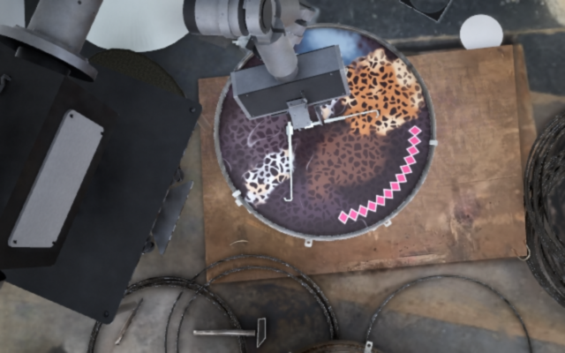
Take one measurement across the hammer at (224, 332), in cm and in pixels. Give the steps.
Physical size ~ 15.8 cm
Opposite edges: (193, 332), (255, 332)
Apparent size = 255 - 193 = 62 px
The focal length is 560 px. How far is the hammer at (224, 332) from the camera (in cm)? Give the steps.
Distance = focal length * physical size / apparent size = 560 * 15.8 / 62 = 142.7 cm
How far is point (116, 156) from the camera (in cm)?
119.0
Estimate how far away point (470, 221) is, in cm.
145.0
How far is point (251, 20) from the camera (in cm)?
64.5
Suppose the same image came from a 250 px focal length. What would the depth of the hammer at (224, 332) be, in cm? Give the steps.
Distance = focal length * physical size / apparent size = 250 * 15.8 / 62 = 63.7 cm
